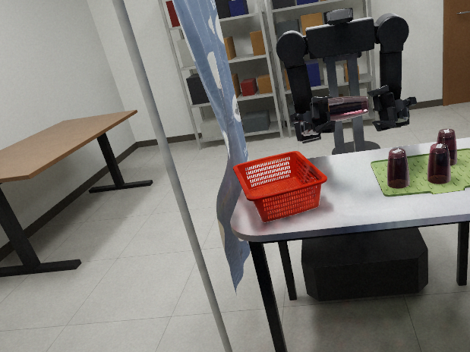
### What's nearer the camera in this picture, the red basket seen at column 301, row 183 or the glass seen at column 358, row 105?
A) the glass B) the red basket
A)

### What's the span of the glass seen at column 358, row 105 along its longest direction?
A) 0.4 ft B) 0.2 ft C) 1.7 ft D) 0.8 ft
A)

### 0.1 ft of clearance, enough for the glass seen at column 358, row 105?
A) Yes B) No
B)

